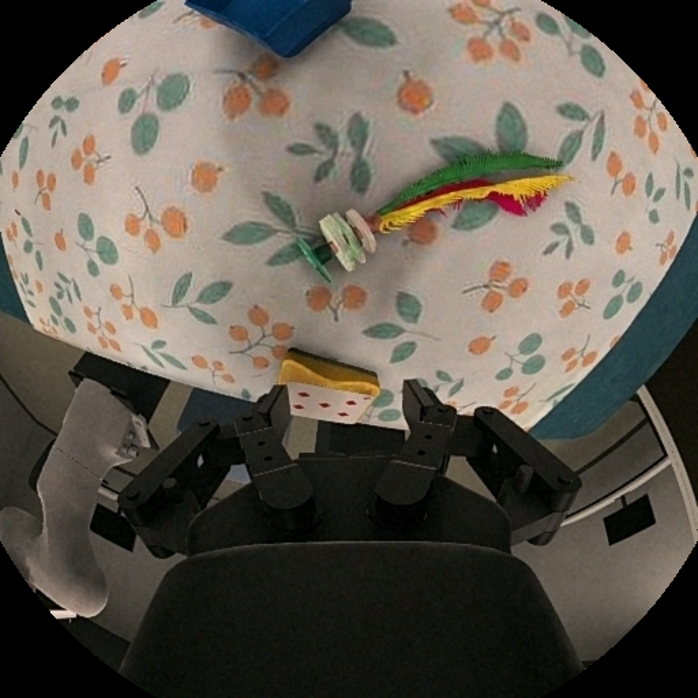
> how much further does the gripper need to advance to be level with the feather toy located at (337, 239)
0.019 m
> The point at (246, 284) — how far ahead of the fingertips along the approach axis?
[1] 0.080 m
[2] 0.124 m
[1] 0.080 m
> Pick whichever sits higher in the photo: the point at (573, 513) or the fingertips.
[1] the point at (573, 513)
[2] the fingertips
[2] the fingertips
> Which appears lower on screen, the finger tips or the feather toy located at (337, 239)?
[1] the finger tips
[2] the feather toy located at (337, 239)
[1] the finger tips
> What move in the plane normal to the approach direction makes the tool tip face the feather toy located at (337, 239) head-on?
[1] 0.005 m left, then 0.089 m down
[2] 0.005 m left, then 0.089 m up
[2] 0.005 m left, then 0.089 m up
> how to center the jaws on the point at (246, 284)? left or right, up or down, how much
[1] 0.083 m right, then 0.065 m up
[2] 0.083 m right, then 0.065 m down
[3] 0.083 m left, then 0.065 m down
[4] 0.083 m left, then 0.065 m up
[4] 0.083 m left, then 0.065 m up
